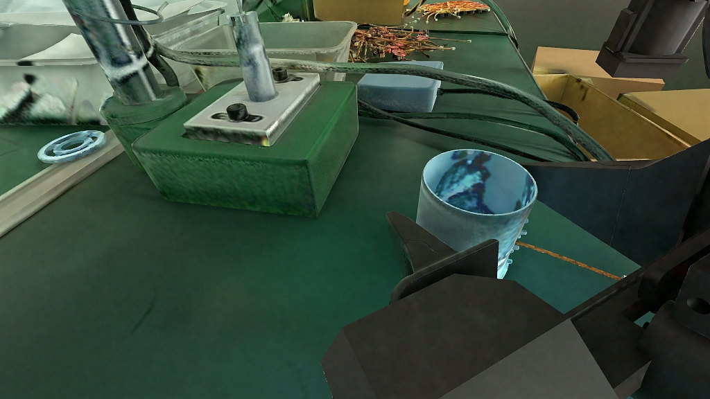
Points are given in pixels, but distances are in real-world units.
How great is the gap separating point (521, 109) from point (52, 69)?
0.456 m

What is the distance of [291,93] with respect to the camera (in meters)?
0.221

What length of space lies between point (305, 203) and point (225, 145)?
6.2 cm

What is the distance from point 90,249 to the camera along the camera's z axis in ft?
0.628

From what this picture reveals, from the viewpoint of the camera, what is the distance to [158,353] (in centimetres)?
14.0

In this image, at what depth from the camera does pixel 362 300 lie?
15.5 centimetres

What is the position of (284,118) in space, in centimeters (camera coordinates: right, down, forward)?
(-4.7, -5.4, 19.8)

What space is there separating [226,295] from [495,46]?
51.8cm

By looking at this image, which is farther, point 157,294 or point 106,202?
point 106,202

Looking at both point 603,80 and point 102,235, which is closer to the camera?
point 102,235

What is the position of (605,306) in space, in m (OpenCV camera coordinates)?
(0.066, 0.028, 0.078)

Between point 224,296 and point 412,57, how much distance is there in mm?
422

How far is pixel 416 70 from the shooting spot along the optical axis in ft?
0.748

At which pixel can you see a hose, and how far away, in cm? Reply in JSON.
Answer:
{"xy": [581, 138], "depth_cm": 20.7}

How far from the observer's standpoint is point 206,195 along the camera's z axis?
20.8cm

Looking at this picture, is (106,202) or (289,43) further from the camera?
(289,43)

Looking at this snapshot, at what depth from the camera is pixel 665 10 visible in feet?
1.025

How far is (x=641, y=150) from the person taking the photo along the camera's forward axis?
821 mm

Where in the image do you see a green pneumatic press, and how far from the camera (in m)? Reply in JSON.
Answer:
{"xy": [290, 161], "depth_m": 0.173}

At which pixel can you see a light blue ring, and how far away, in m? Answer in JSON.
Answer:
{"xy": [75, 137], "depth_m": 0.288}
